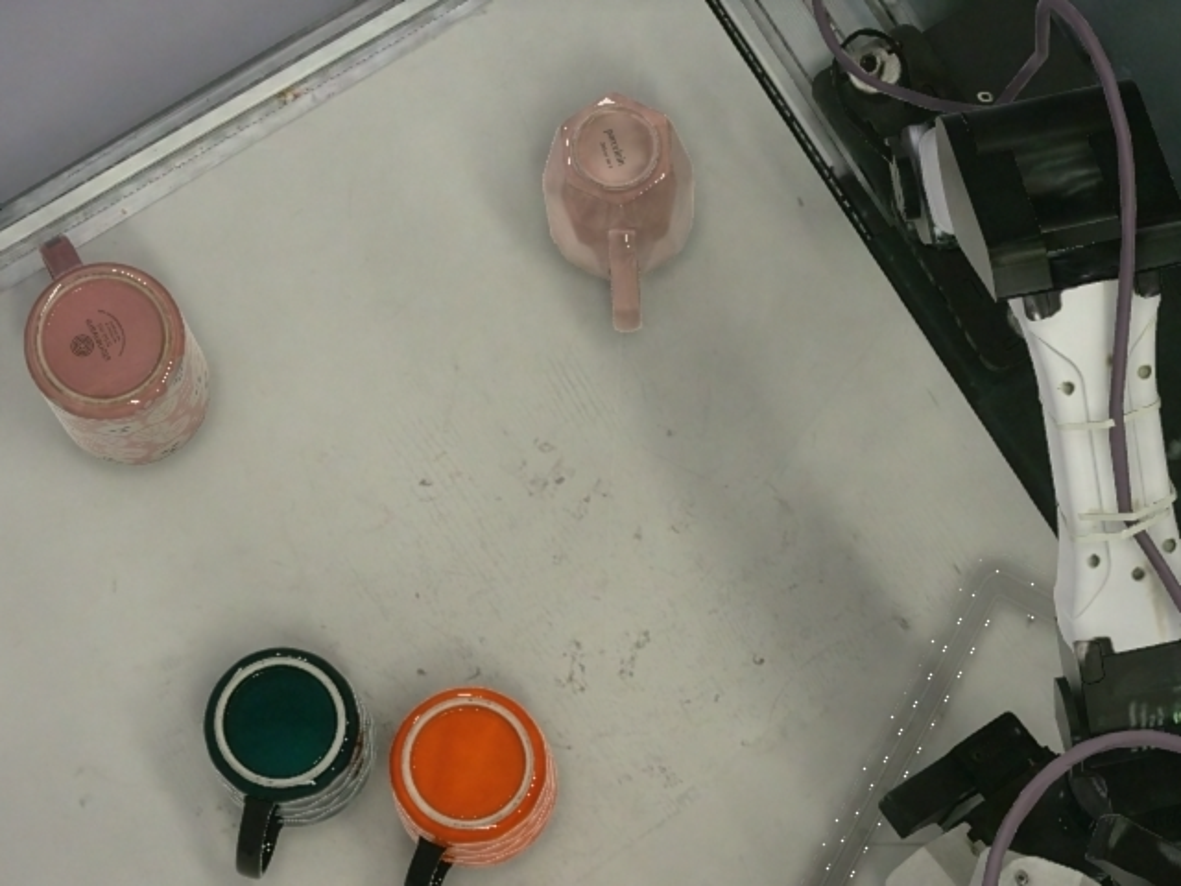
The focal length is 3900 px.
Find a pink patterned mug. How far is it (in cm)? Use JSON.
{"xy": [111, 340], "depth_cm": 208.3}
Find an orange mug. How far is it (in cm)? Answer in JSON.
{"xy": [493, 787], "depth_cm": 205.6}
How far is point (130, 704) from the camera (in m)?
2.157
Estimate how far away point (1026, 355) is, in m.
2.160
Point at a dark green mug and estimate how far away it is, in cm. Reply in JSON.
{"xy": [266, 741], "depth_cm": 206.5}
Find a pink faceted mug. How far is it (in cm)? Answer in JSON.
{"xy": [608, 168], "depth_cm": 210.1}
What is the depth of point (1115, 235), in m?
2.178
